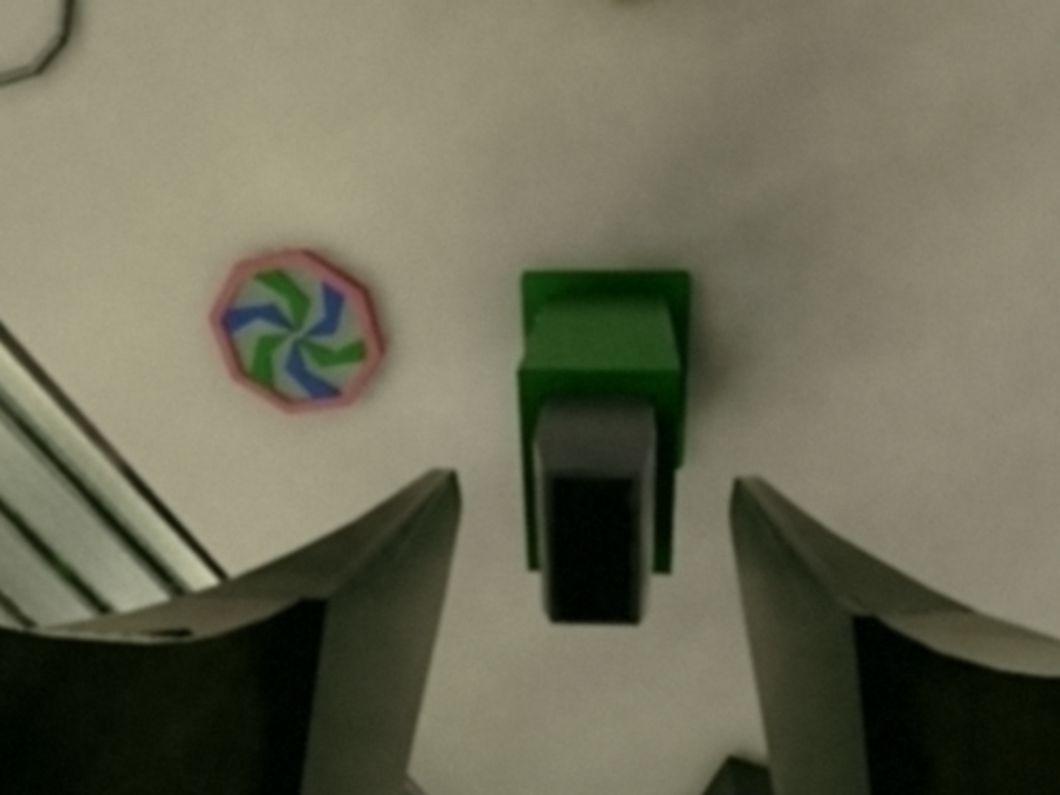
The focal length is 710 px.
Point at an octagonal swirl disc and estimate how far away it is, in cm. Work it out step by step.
Location: (282, 309)
Edges: (223, 284), (370, 377)
Span in pixels = √((370 - 223)² + (377 - 284)²) = 174 px
Actual span ≈ 4.6 cm
Distance from the camera = focal length · actual span / span in pixels = 710 · 4.6 / 174 = 18.8 cm
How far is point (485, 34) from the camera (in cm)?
17.4
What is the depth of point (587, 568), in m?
0.143
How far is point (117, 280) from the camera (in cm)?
20.3
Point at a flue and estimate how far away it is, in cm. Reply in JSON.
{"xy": [595, 539], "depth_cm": 15.3}
